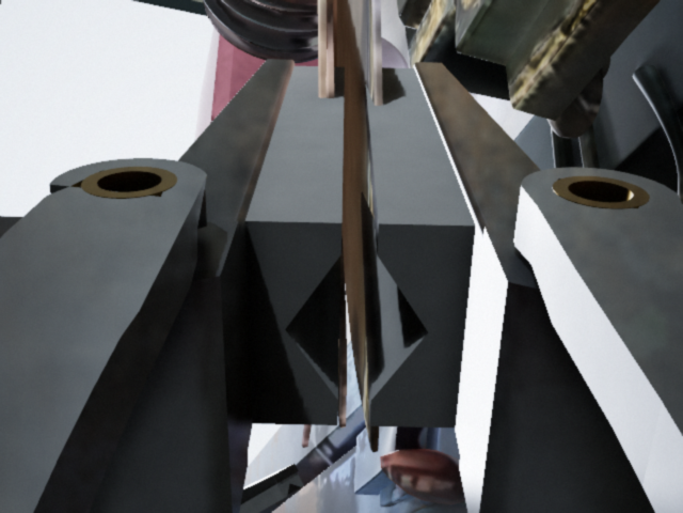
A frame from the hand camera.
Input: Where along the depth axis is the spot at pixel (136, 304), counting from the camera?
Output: I'd estimate 1.4 inches.
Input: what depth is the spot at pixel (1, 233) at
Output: Looks like 2.1 inches.
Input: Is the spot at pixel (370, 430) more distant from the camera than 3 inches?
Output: yes
